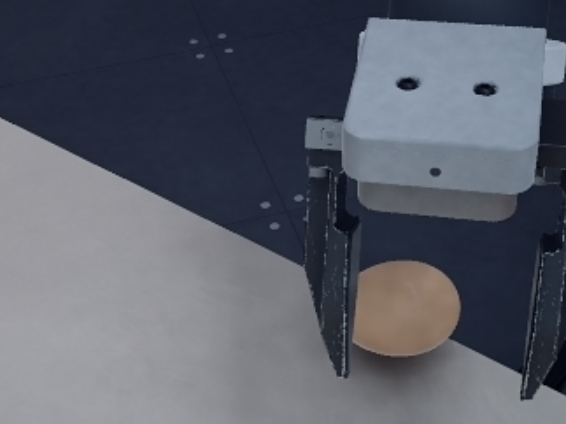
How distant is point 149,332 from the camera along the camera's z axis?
0.55 metres

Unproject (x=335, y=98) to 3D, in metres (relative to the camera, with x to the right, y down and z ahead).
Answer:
(0.087, -0.187, 2.121)

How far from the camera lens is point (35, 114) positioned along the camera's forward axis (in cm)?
213.0

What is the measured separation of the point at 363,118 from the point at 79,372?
0.822ft

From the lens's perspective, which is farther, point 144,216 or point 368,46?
point 144,216

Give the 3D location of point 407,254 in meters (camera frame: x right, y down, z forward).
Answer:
(0.175, 0.061, 1.808)

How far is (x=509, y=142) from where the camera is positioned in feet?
1.04

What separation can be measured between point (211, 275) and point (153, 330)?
42 mm

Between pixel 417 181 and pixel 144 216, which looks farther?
pixel 144 216

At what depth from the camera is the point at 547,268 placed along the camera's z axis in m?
0.40

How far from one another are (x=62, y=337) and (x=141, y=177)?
1436mm

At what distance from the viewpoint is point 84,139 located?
2.07 m

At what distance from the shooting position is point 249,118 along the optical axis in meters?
2.09

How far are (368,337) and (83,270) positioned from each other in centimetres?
14.7

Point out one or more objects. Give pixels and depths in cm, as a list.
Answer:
- loose brown egg [402, 321]: 50.9 cm

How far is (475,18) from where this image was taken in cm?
37.8

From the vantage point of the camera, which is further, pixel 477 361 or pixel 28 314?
pixel 28 314

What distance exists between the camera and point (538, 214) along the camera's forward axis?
1.86 meters
